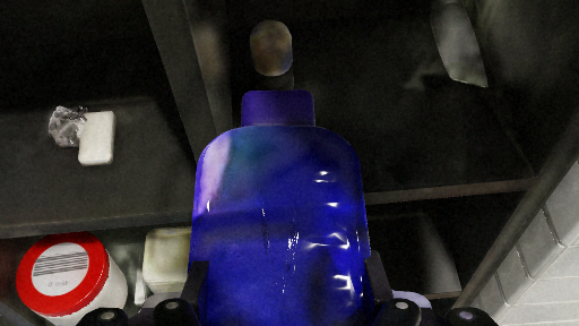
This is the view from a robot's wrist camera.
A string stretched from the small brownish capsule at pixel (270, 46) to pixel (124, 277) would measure 368 millimetres.
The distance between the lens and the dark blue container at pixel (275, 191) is 217 millimetres.
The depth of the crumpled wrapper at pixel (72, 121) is 449 millimetres.
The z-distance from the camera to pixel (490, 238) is 530 millimetres.
